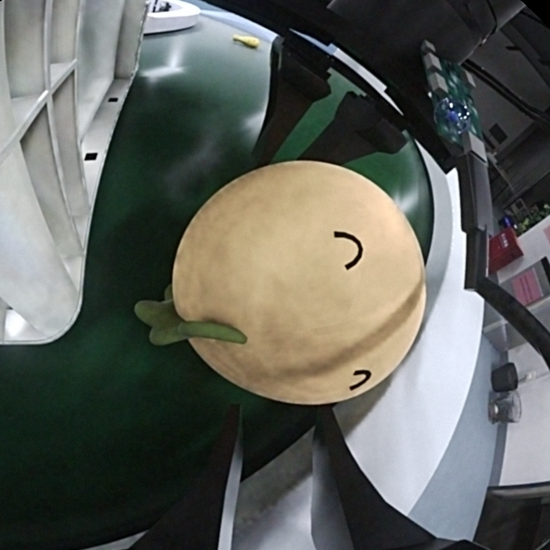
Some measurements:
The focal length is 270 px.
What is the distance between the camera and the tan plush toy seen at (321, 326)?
Depth: 0.054 meters.
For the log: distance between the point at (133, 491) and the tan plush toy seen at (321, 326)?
It's about 0.103 meters.
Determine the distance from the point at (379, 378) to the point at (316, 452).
Best guess: 0.031 meters.
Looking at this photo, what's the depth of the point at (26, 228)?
It's 0.042 meters away.
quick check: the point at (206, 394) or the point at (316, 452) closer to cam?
I'd say the point at (316, 452).
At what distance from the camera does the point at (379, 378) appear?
Its depth is about 0.067 meters.
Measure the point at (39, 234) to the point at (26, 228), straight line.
approx 0.007 meters
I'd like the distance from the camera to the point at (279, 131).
The point at (279, 131) sits about 0.107 meters away.
